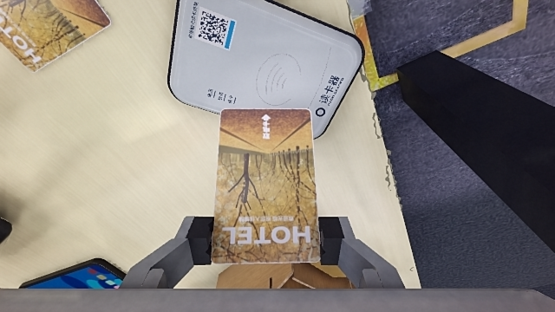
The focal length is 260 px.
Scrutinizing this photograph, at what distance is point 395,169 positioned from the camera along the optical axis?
1.205 m

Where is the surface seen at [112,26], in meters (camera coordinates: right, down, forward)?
(-0.120, -0.095, 0.188)

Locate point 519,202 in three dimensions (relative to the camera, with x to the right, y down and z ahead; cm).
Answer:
(47.4, 9.1, 50.5)

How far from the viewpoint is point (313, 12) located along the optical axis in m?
0.184

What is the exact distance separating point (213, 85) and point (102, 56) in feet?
0.302

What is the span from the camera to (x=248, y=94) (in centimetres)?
19.7

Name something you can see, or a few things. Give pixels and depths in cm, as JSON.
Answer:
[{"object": "card", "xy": [274, 221], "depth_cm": 13.1}]

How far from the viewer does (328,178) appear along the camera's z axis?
0.274 metres

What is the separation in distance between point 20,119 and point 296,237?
0.271m

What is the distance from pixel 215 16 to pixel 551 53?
1.277 meters

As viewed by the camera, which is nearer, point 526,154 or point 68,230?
point 68,230

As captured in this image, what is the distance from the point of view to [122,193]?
11.22 inches

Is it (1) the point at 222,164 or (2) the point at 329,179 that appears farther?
(2) the point at 329,179

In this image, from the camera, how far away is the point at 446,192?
1.296m

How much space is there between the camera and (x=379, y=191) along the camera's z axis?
28.6 centimetres

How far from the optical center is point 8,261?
0.358 meters

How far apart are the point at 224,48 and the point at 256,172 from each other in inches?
3.69

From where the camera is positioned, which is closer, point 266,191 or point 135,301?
point 135,301
